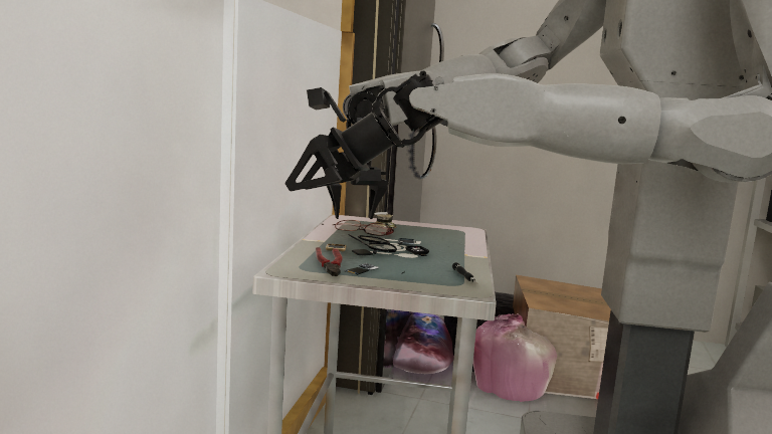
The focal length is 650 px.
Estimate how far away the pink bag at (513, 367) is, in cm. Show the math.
Physical span ≈ 28.6 cm
Edges: (510, 399), (519, 314)
Span in the image = sqrt((519 - 510)^2 + (399 - 314)^2) = 85 px
Distance from the camera = focal length * physical span / span in the image = 650 * 28.6 / 85 = 218.7 cm
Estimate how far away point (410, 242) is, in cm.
145.3
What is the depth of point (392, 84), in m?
1.248
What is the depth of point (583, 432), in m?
1.440
